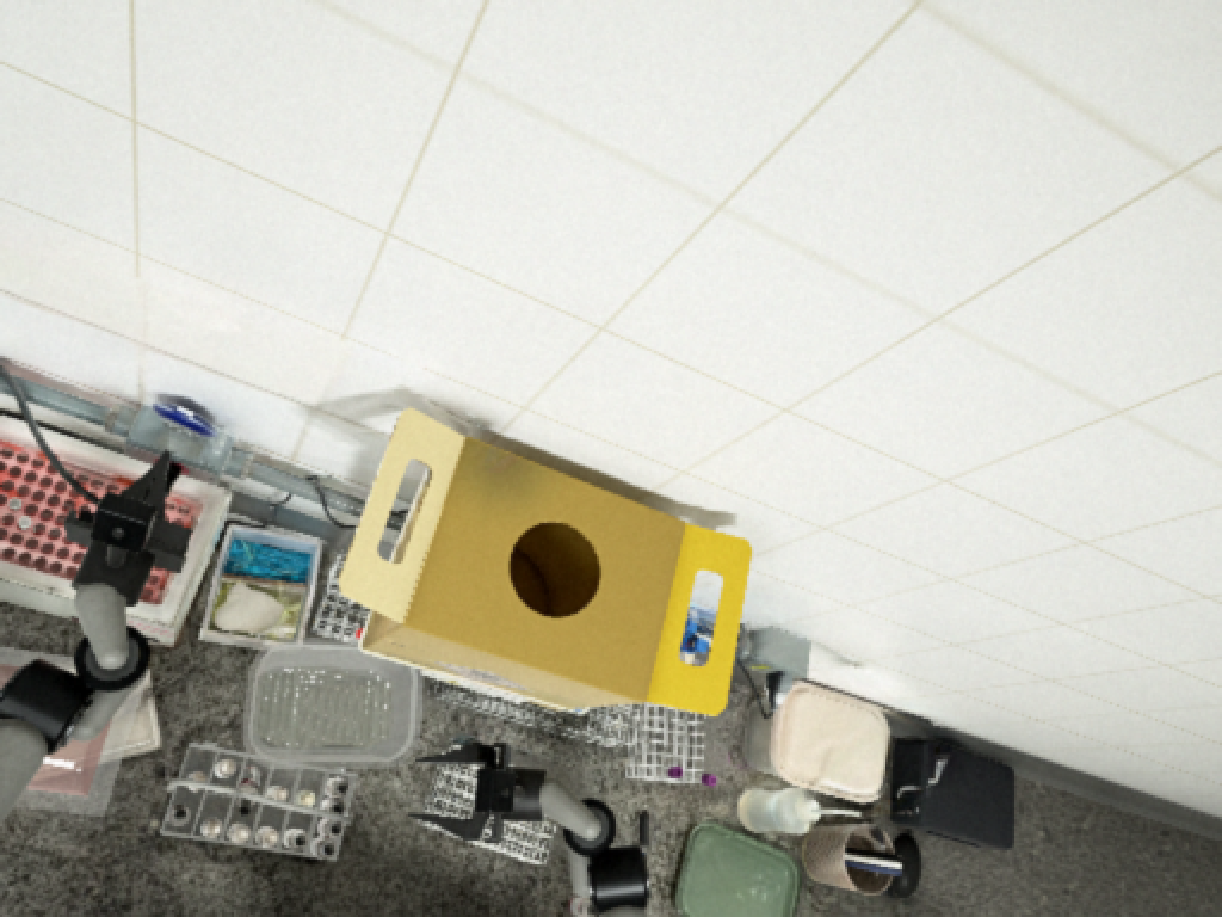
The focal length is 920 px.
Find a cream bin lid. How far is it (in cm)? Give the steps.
Location: (834, 724)
Edges: (818, 792), (845, 695)
Span in the image = √((845 - 818)² + (792 - 695)²) = 101 px
Real span ≈ 15.2 cm
Distance from the camera = focal length × real span / span in the image = 920 × 15.2 / 101 = 138.5 cm
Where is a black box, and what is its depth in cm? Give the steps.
Location: (924, 779)
Edges: (892, 776), (1014, 811)
Span in the image = √((1014 - 892)² + (811 - 776)²) = 127 px
Real span ≈ 21.7 cm
Distance from the camera = focal length × real span / span in the image = 920 × 21.7 / 127 = 157.2 cm
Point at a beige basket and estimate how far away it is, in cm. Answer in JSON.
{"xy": [872, 837], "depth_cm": 142.4}
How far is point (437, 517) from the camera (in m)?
0.767
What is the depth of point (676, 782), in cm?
139.5
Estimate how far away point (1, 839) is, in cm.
103.1
